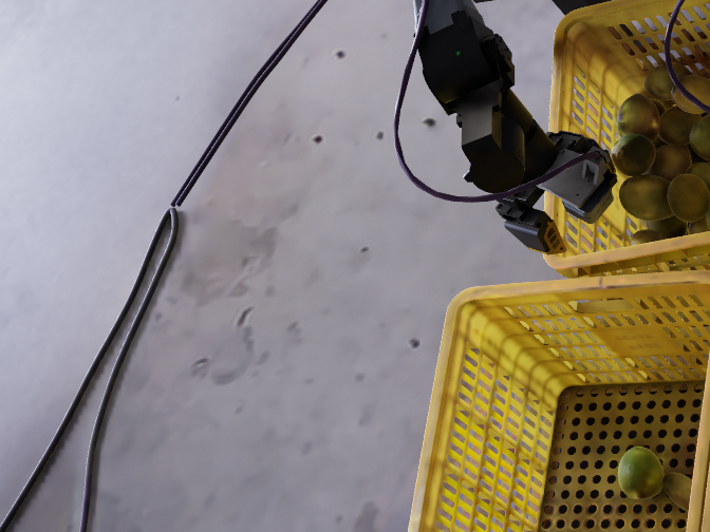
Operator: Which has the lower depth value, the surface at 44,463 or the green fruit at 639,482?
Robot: The green fruit at 639,482.
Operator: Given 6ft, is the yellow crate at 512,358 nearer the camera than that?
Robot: No.
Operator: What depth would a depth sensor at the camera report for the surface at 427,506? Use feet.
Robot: 7.9ft.
